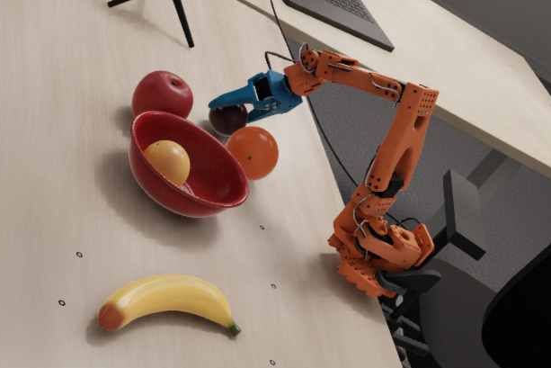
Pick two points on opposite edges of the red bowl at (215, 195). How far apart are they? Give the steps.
True size ≈ 15.1 cm
Opposite edges: (130, 132), (239, 205)
Size in pixels = √((239 - 130)² + (205 - 132)²) = 131 px
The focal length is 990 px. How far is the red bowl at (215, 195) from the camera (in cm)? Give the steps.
Depth = focal length · true size / size in pixels = 990 · 15.1 / 131 = 114.1 cm
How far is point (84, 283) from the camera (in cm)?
97.9
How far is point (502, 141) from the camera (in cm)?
223.4
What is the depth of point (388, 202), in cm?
127.9
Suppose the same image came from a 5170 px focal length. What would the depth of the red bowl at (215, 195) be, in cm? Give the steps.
Depth = focal length · true size / size in pixels = 5170 · 15.1 / 131 = 595.9 cm
